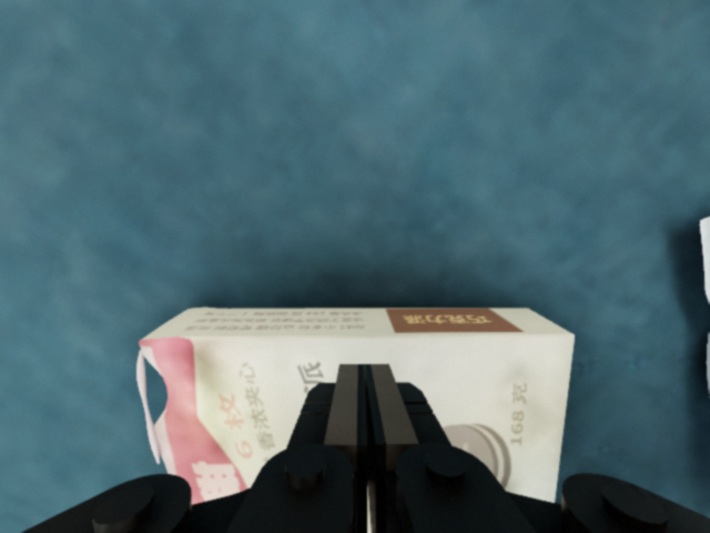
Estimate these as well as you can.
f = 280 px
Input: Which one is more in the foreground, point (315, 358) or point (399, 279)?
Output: Point (315, 358)
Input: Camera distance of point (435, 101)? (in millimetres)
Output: 120mm
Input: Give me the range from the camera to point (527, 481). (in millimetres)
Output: 115mm
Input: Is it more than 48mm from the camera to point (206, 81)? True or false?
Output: True
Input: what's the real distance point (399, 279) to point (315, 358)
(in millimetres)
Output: 53mm
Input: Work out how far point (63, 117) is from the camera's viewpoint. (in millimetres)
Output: 120mm
